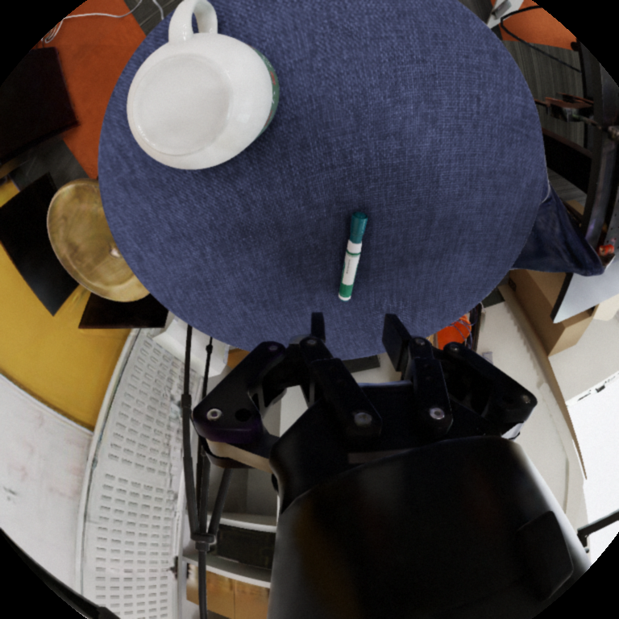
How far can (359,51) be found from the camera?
148 millimetres

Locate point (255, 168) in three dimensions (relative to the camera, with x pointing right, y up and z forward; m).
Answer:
(-0.055, 0.145, 0.240)

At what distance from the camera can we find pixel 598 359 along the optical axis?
79.7cm

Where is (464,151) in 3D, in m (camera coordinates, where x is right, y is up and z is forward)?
(0.168, 0.171, 0.213)

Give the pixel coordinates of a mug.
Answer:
(204, 93)

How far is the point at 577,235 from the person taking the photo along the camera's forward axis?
0.755 ft

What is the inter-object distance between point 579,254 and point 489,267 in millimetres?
154

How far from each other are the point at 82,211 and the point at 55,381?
969 mm

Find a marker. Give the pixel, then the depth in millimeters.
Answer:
[343, 291], 351 millimeters

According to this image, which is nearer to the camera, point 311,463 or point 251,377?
point 311,463

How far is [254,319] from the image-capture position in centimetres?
42.0

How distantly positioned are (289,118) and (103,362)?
1.472 metres

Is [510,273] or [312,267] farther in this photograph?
[510,273]

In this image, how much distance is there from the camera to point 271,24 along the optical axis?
12.8 centimetres

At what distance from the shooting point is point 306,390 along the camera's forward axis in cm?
12.6

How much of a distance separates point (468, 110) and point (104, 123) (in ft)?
1.268

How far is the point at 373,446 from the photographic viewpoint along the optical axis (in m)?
0.071

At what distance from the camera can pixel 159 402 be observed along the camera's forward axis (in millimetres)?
1146

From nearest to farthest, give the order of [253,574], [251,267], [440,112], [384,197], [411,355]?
[411,355]
[440,112]
[384,197]
[251,267]
[253,574]
